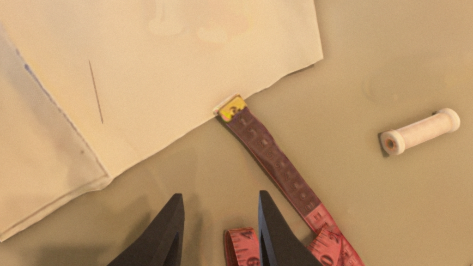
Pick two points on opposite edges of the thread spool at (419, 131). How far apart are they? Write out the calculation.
Physical span ≈ 6.1 cm
Edge pixels: (382, 146), (458, 117)
Span in the image = √((458 − 382)² + (146 − 117)²) = 81 px
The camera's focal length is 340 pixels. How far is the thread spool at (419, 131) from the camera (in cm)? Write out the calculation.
Distance from the camera = focal length × physical span / span in the image = 340 × 6.1 / 81 = 25.6 cm
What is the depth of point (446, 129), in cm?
25.5
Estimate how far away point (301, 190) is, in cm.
23.9
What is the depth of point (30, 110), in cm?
19.2
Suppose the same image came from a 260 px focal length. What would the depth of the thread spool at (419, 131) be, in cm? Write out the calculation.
Distance from the camera = focal length × physical span / span in the image = 260 × 6.1 / 81 = 19.6 cm
